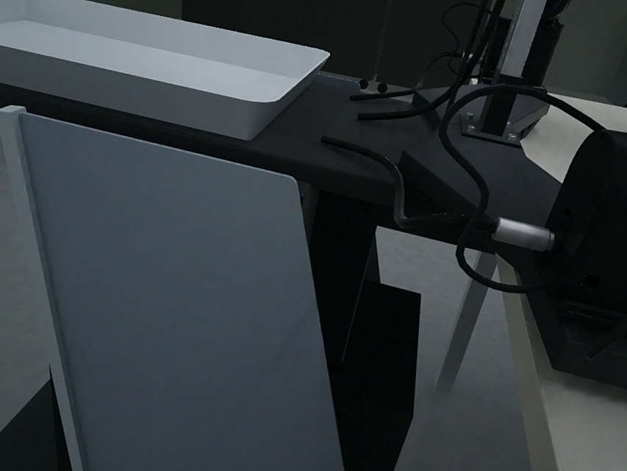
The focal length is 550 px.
What depth does the camera see the spot at (214, 53) at?
Answer: 73.7 cm, roughly.
Would you say the spot at (119, 218) is behind the spot at (130, 357), depth-wise, from the camera's view?
Answer: No.
Could you estimate how far the spot at (192, 460) is from the camera?
Answer: About 61.6 cm from the camera.
